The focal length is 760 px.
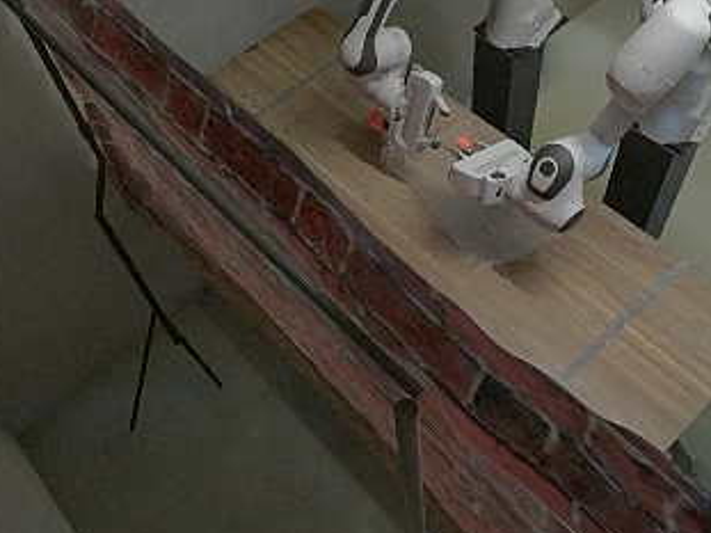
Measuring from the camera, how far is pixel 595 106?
10.002ft

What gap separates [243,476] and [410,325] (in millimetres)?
1740

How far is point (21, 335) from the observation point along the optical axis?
7.376ft

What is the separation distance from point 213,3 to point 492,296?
1.065m

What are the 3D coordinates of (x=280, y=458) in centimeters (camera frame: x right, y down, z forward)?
(-23.5, 59.2, 239.9)

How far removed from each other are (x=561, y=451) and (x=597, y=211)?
3.730 ft

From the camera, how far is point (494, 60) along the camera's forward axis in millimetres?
2095

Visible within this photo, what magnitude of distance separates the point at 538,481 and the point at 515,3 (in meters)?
1.500

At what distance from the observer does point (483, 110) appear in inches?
90.43

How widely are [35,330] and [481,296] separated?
138.6 cm

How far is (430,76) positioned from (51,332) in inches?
56.72

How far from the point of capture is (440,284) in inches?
65.87

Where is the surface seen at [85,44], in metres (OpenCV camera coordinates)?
(-0.423, -0.349, 1.162)

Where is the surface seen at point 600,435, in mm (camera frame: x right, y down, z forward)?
(203, 139, 641)

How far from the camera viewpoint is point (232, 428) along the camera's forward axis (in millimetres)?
2464

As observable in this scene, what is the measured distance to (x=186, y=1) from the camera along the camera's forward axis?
190.2 centimetres

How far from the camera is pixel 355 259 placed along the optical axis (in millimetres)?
840

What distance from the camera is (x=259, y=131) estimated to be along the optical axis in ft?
2.968
